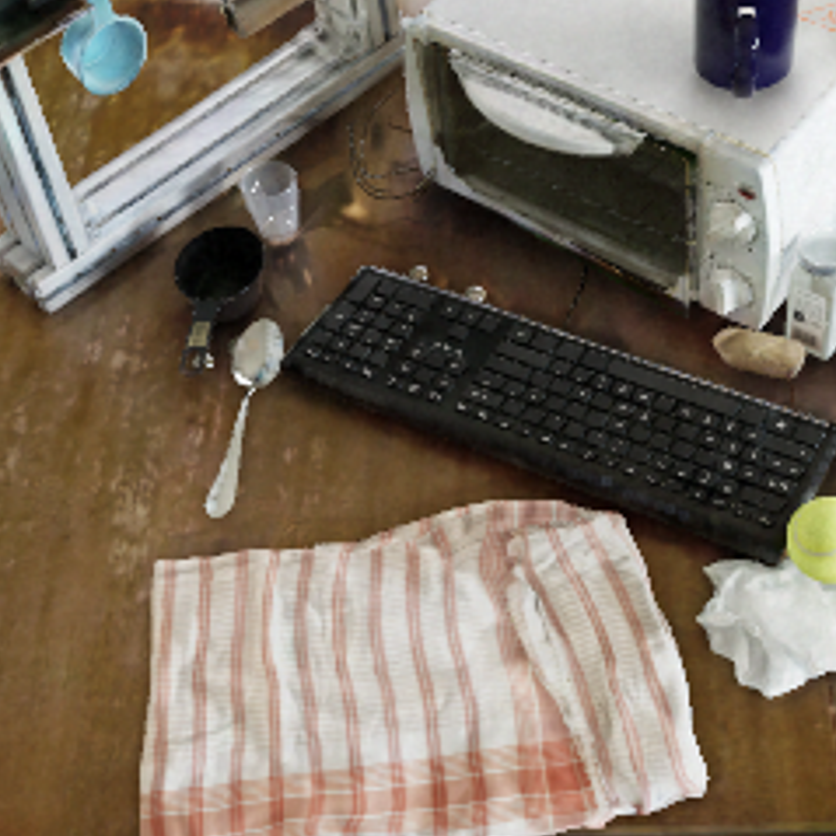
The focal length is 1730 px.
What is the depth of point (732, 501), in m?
1.341
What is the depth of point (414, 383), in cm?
144.7
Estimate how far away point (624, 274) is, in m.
1.497
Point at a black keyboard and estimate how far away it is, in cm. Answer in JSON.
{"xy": [746, 463], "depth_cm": 136.8}
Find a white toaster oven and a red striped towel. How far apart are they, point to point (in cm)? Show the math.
White toaster oven: at (669, 166), depth ~ 135.8 cm
Red striped towel: at (281, 655), depth ~ 130.8 cm
Difference across the image ~ 48.0 cm
Depth difference = 135.8 - 130.8 = 5.0 cm
Distance = sqrt(difference across the image**2 + depth difference**2) = sqrt(48.0**2 + 5.0**2) = 48.3 cm
